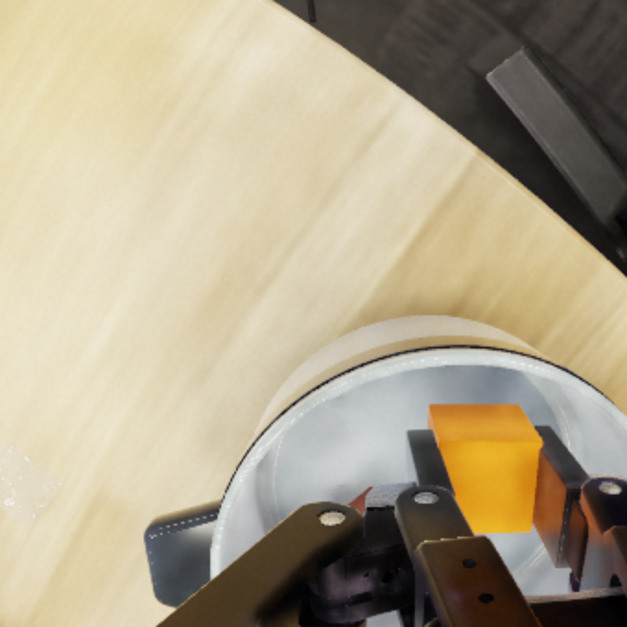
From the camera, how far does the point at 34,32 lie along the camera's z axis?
0.612 feet

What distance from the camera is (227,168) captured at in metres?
0.195

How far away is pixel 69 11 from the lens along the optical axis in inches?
7.29

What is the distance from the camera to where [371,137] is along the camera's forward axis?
19.1 centimetres

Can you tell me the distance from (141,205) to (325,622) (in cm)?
13.5

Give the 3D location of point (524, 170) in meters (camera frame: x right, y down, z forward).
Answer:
(0.300, -0.213, 0.904)

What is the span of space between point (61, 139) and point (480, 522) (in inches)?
6.59

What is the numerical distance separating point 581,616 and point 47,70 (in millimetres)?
204

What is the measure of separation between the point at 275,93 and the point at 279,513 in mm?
136

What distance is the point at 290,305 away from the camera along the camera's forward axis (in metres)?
0.203

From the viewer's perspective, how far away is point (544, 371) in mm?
141

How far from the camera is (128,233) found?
19.9 cm

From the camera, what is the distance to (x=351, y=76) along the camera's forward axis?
18.8 centimetres

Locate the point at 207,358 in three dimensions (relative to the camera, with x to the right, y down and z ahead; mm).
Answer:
(-34, 14, 207)

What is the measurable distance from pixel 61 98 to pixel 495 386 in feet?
0.543

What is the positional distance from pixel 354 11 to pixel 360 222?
0.783 meters

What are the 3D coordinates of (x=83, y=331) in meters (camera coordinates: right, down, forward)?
(-0.075, 0.004, 0.206)

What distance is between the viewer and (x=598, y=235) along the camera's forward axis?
36.15 inches
